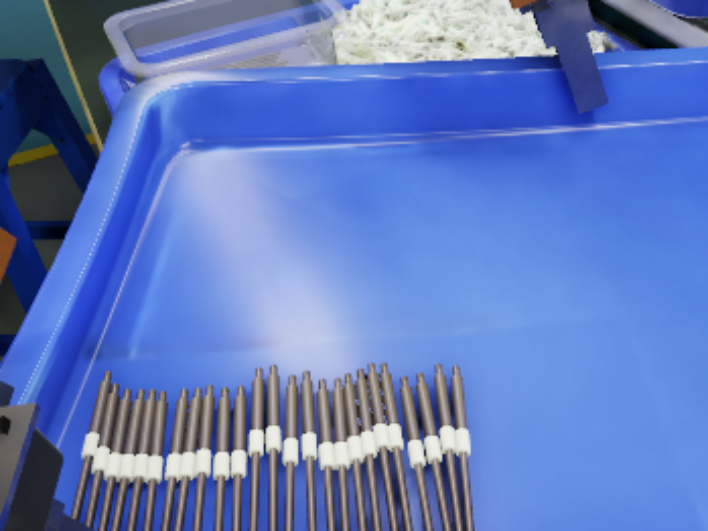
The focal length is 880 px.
- z offset the clear plastic box seen at (157, 21) from the pin seen at (272, 428): 42.7 centimeters
- sensor-to-spot at pixel (587, 327) distance: 35.4 centimeters
- camera range gap the spot at pixel (45, 213) over the spot at pixel (668, 392): 170.8 centimeters
- more distant: the spot at pixel (640, 519) or the spot at pixel (455, 333): the spot at pixel (455, 333)
- true distance the pin seen at (272, 428) to the spot at pixel (668, 392): 14.6 centimeters
- the spot at pixel (191, 404) distance to camera: 33.5 centimeters
- straight-line distance the spot at pixel (455, 333) to the clear plastic box seen at (157, 21): 49.7 centimeters
- the spot at pixel (116, 471) z distance from camera: 31.6 centimeters
